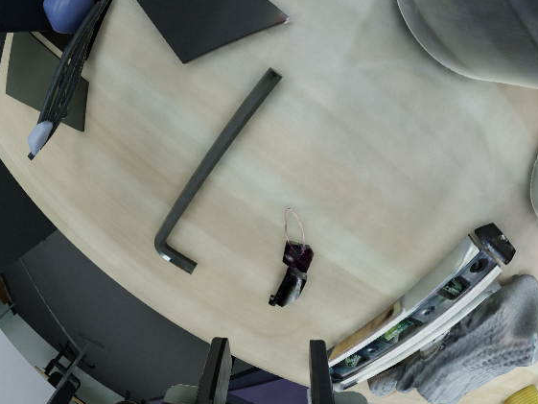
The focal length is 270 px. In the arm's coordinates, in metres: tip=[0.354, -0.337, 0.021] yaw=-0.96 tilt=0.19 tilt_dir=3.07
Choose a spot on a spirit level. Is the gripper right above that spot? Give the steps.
Spirit level: pixel (461, 263)
Where the gripper would land: (290, 250)
Error right in the picture ≈ 0.118 m
Error up in the picture ≈ 0.001 m
Picture right, in the arm's axes = (cos(yaw), sin(yaw)) = (cos(-0.96), sin(-0.96)) = (0.574, -0.819)
Picture up, in the arm's axes = (-sin(yaw), cos(yaw)) = (0.819, 0.574)
Move = error right × picture right + error up × picture up = 0.118 × (0.574, -0.819) + 0.001 × (0.819, 0.574) = (0.069, -0.096) m
New position = tip + move = (0.354, -0.337) + (0.069, -0.096) = (0.423, -0.433) m
Length of the move = √(0.069² + (-0.096)²) = 0.118 m
Lined up (within 0.02 m)? 0.118 ≥ 0.02, so no
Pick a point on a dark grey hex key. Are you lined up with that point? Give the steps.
Dark grey hex key: pixel (235, 130)
Where the gripper would land: (290, 250)
Error right in the picture ≈ -0.029 m
Error up in the picture ≈ 0.082 m
Picture right, in the arm's axes = (cos(yaw), sin(yaw)) = (cos(-0.96), sin(-0.96)) = (0.574, -0.819)
Picture up, in the arm's axes = (-sin(yaw), cos(yaw)) = (0.819, 0.574)
Move = error right × picture right + error up × picture up = -0.029 × (0.574, -0.819) + 0.082 × (0.819, 0.574) = (0.051, 0.071) m
New position = tip + move = (0.354, -0.337) + (0.051, 0.071) = (0.405, -0.266) m
Length of the move = √(0.051² + 0.071²) = 0.087 m
Lined up (within 0.02 m)? 0.087 ≥ 0.02, so no
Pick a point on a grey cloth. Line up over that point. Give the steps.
Grey cloth: pixel (521, 336)
Where the gripper would land: (290, 250)
Error right in the picture ≈ 0.190 m
Error up in the picture ≈ -0.055 m
Picture right, in the arm's axes = (cos(yaw), sin(yaw)) = (cos(-0.96), sin(-0.96)) = (0.574, -0.819)
Picture up, in the arm's axes = (-sin(yaw), cos(yaw)) = (0.819, 0.574)
Move = error right × picture right + error up × picture up = 0.190 × (0.574, -0.819) + (-0.055) × (0.819, 0.574) = (0.064, -0.187) m
New position = tip + move = (0.354, -0.337) + (0.064, -0.187) = (0.418, -0.524) m
Length of the move = √(0.064² + (-0.187)²) = 0.198 m
Already lined up (within 0.02 m)? 0.198 ≥ 0.02, so no
